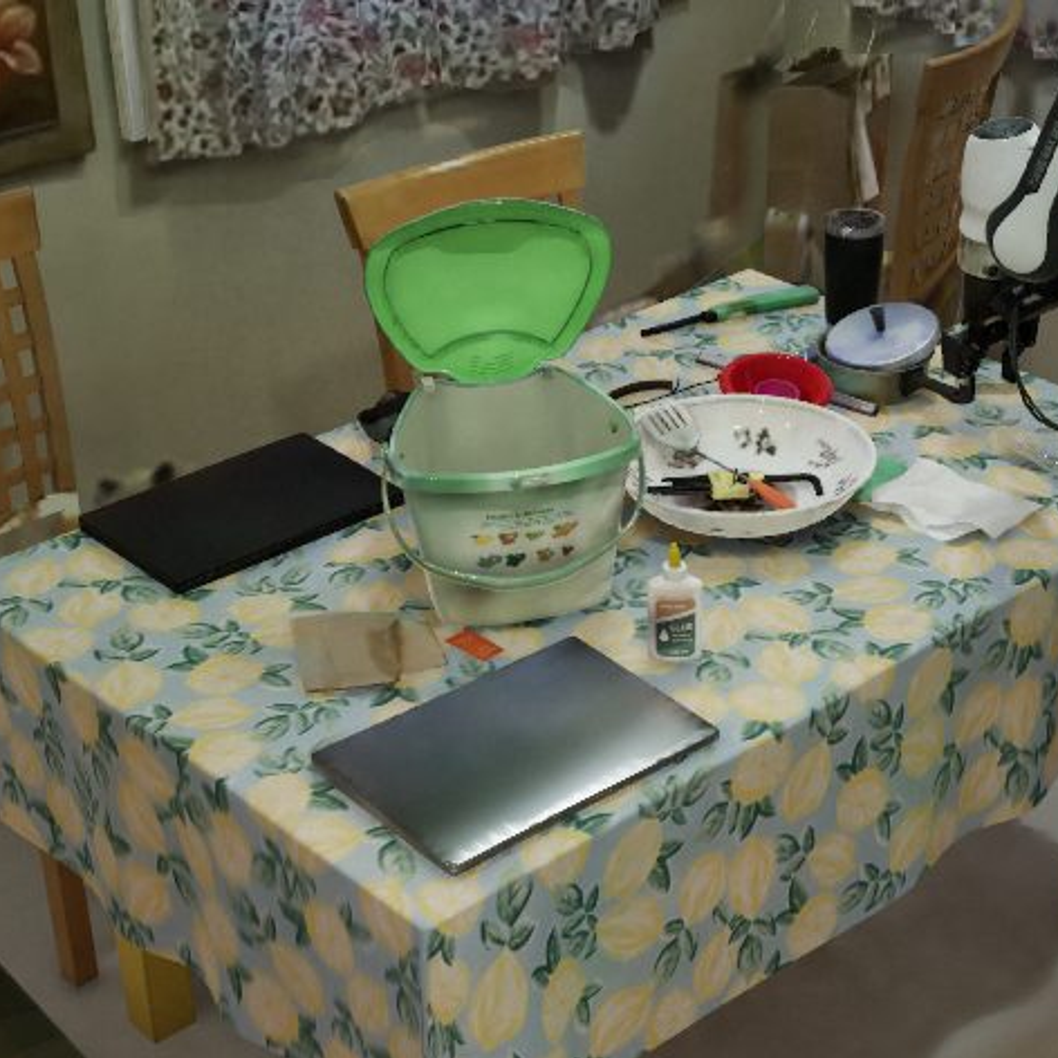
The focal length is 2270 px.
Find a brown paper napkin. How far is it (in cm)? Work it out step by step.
Location: (364, 646)
Endpoints: (296, 656), (436, 638)
Apparent span = √((436 − 296)² + (656 − 638)²) = 141 px
Actual span ≈ 15.6 cm
Depth = focal length × actual span ÷ apparent span = 2270 × 15.6 ÷ 141 = 251.1 cm
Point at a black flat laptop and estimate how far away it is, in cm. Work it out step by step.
Location: (254, 525)
Endpoints: (121, 558), (363, 466)
Apparent span = √((363 − 121)² + (558 − 466)²) = 259 px
Actual span ≈ 33.4 cm
Depth = focal length × actual span ÷ apparent span = 2270 × 33.4 ÷ 259 = 292.7 cm
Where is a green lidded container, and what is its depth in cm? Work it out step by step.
Location: (521, 512)
Endpoints: (471, 201), (534, 618)
Apparent span = √((534 − 471)² + (618 − 201)²) = 422 px
Actual span ≈ 46.9 cm
Depth = focal length × actual span ÷ apparent span = 2270 × 46.9 ÷ 422 = 252.3 cm
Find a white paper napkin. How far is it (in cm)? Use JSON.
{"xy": [938, 487], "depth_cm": 282.5}
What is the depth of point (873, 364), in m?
3.021
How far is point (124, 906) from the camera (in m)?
2.544
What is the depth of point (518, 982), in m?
2.172
